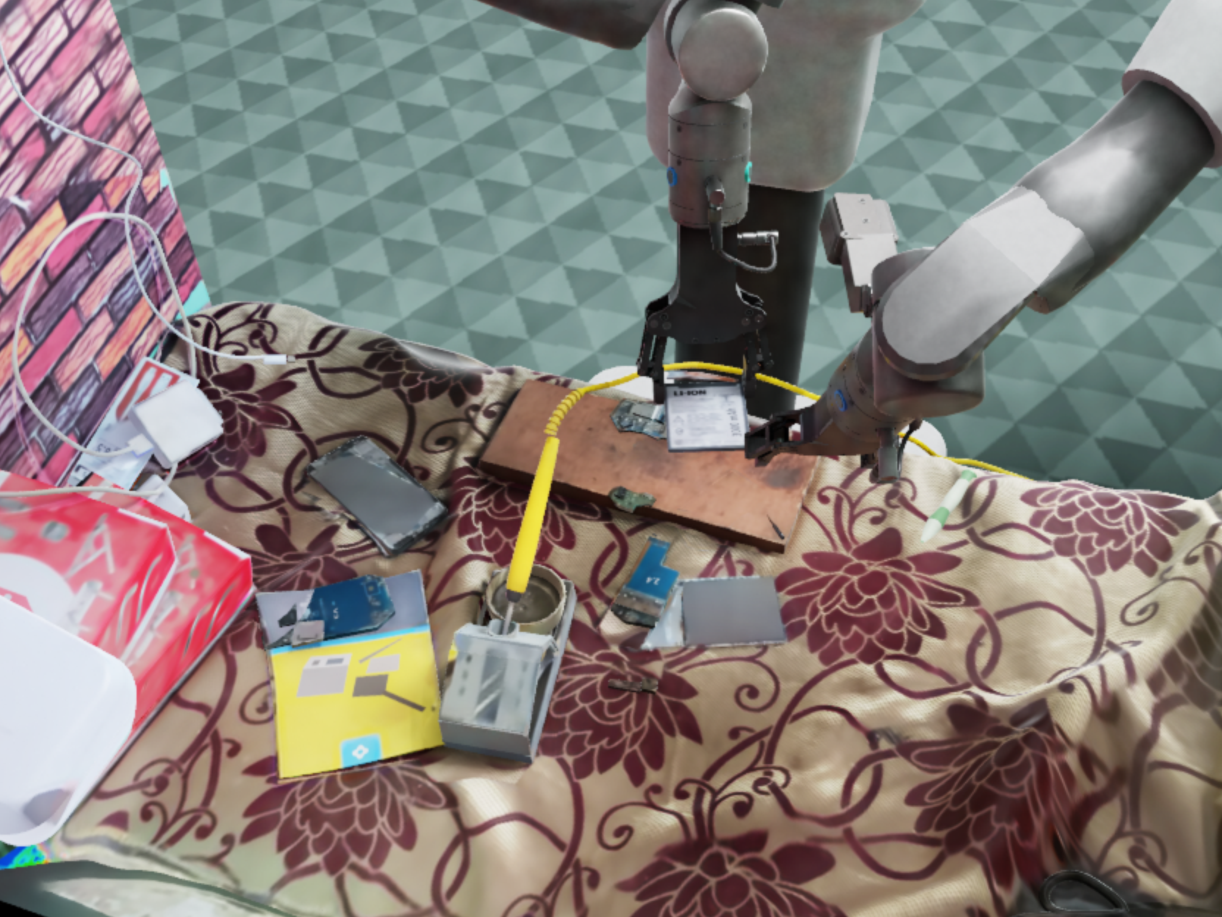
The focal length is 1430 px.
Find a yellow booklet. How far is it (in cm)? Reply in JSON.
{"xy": [363, 687], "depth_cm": 116.7}
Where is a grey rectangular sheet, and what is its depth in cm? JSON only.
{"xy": [723, 606], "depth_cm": 119.7}
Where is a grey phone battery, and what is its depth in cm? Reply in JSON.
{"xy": [696, 428], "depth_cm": 110.9}
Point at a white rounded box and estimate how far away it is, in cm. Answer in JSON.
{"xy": [16, 707], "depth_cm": 96.8}
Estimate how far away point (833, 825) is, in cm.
106.6
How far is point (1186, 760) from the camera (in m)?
1.092
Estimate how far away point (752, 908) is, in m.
1.035
